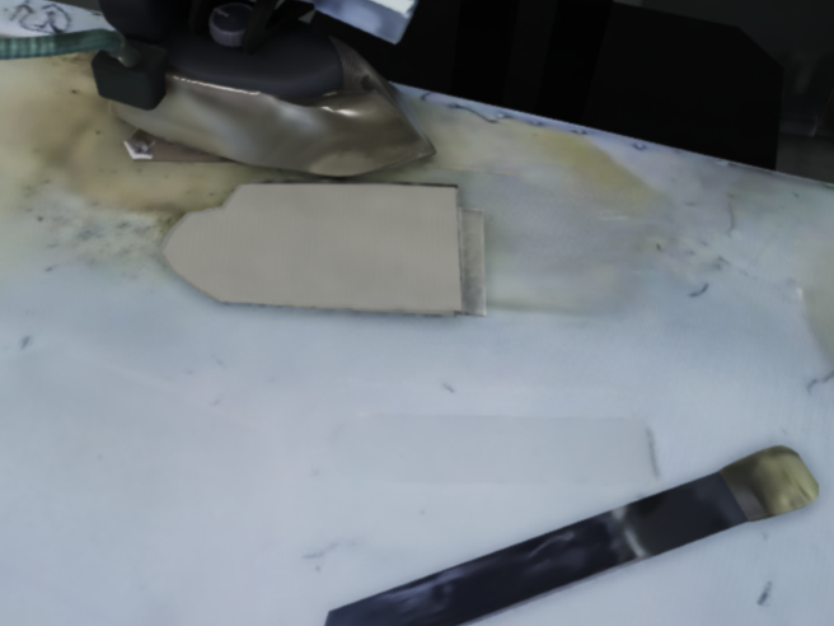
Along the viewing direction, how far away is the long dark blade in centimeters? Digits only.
41.4

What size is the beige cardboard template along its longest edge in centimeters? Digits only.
14.9

